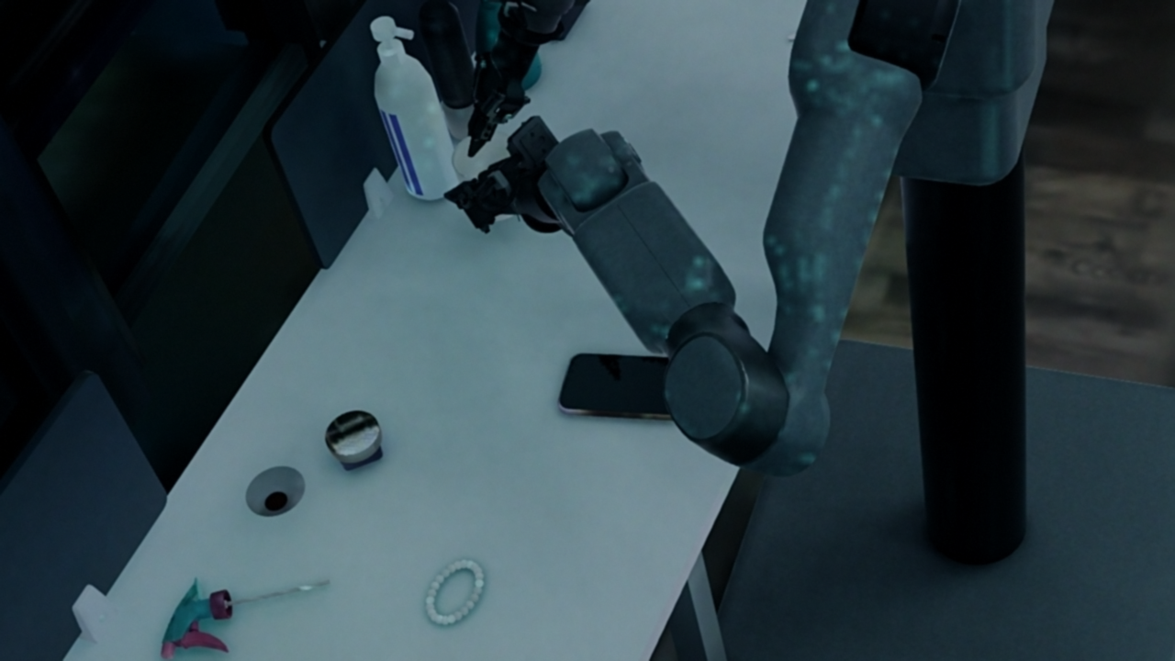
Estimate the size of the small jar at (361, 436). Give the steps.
Physical size: about 6.1 cm
Edge pixels: (328, 449), (380, 429)
Size in the image = sqrt((380 - 328)^2 + (449 - 429)^2) = 56 px
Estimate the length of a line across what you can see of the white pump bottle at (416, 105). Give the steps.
Physical size: about 7.1 cm
Edge pixels: (381, 117), (437, 98)
Size in the image = sqrt((437 - 381)^2 + (117 - 98)^2) = 59 px
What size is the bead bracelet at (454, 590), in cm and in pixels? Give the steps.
Physical size: about 7.6 cm
Edge pixels: (431, 618), (477, 565)
Size in the image = sqrt((477 - 431)^2 + (618 - 565)^2) = 70 px
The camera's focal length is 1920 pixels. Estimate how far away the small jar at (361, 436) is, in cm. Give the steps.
Depth = focal length * physical size / size in the image = 1920 * 6.1 / 56 = 209.1 cm
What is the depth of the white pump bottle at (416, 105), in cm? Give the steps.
Depth = focal length * physical size / size in the image = 1920 * 7.1 / 59 = 231.1 cm
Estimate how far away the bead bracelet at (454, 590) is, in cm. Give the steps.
Depth = focal length * physical size / size in the image = 1920 * 7.6 / 70 = 208.5 cm
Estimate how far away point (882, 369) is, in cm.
272.3
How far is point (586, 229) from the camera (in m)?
1.765
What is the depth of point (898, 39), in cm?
157.9
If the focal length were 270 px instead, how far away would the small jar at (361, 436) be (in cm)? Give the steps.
Depth = focal length * physical size / size in the image = 270 * 6.1 / 56 = 29.4 cm
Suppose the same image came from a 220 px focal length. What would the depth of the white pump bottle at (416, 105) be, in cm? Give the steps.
Depth = focal length * physical size / size in the image = 220 * 7.1 / 59 = 26.5 cm
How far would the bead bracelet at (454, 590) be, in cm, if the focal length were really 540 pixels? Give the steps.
Depth = focal length * physical size / size in the image = 540 * 7.6 / 70 = 58.6 cm
